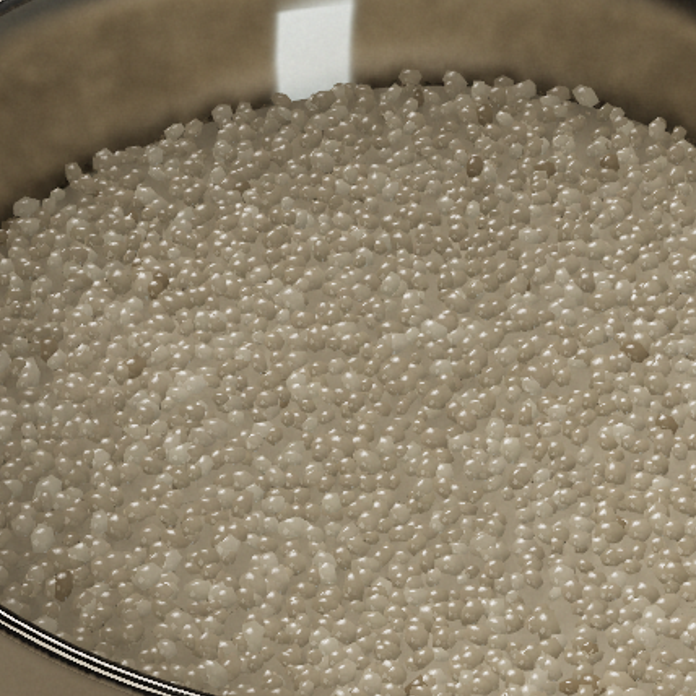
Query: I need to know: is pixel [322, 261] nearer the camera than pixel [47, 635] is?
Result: Nope.
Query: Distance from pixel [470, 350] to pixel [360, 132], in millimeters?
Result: Approx. 45 mm.
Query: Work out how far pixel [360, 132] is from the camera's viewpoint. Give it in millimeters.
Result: Approx. 307 mm.
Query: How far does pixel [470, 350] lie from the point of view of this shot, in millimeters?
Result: Approx. 276 mm.
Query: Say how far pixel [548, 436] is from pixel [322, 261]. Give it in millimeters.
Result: Approx. 40 mm.
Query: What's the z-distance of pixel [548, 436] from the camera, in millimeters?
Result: Approx. 269 mm.
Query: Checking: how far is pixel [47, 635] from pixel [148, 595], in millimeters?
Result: Approx. 45 mm.
